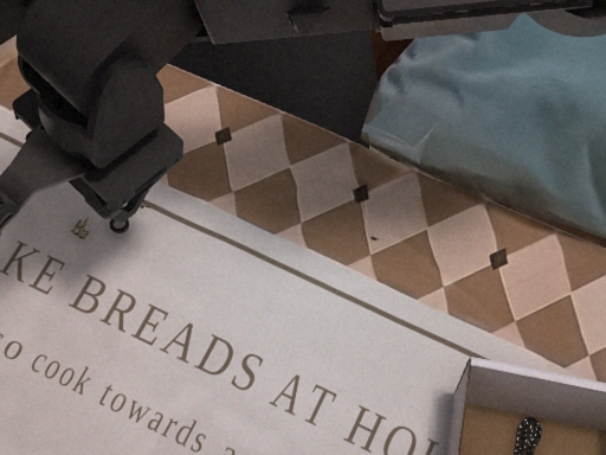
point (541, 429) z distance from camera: 83.5 centimeters.
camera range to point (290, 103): 121.5 centimeters.
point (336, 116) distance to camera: 121.0 centimeters.
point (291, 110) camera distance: 121.1 centimeters.
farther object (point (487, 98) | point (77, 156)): Point (487, 98).
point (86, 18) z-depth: 65.8 centimeters.
